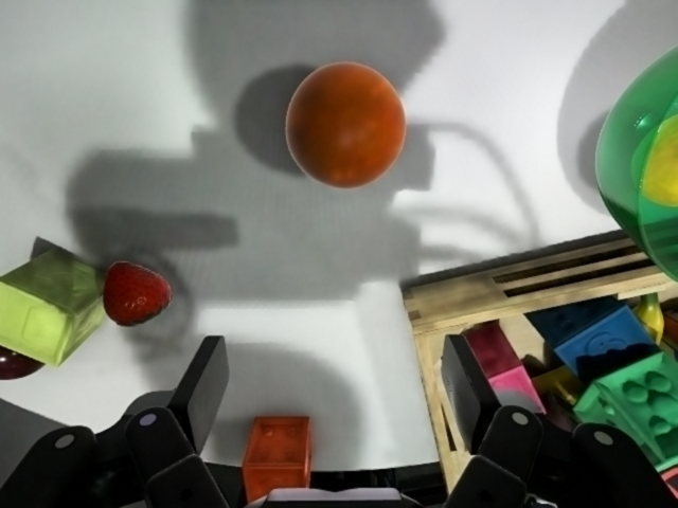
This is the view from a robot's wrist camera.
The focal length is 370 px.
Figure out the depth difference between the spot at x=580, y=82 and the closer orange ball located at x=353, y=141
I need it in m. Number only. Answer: 0.053
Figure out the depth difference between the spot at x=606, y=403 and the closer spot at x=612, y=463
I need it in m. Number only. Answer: 0.156
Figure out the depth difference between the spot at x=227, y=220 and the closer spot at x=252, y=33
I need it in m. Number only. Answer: 0.049
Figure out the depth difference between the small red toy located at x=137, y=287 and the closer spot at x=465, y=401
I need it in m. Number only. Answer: 0.147
